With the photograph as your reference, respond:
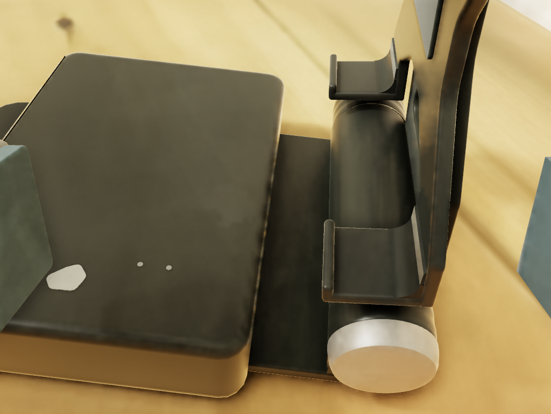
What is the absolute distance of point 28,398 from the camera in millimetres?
106

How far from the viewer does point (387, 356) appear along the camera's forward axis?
92 millimetres

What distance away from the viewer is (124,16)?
21.9 cm

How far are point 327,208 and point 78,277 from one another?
7.1cm

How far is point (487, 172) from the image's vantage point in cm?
16.6

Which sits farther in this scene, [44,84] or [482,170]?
[482,170]

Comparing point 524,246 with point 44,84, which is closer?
point 524,246

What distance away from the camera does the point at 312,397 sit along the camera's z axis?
11.0 cm

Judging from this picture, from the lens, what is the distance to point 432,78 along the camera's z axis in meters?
0.084

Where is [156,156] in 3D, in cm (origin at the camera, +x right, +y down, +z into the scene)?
(-3.0, -1.3, 12.8)

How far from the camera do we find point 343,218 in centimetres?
11.4

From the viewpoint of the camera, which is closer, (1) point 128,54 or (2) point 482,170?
(2) point 482,170

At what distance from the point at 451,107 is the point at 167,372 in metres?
0.072

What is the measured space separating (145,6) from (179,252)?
0.160 meters

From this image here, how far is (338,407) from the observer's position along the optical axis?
0.109 metres

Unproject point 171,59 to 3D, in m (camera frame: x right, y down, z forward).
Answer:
(-0.041, -0.058, 0.199)

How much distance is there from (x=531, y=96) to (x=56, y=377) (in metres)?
0.191

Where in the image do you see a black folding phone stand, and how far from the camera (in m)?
(140,203), 0.116 m
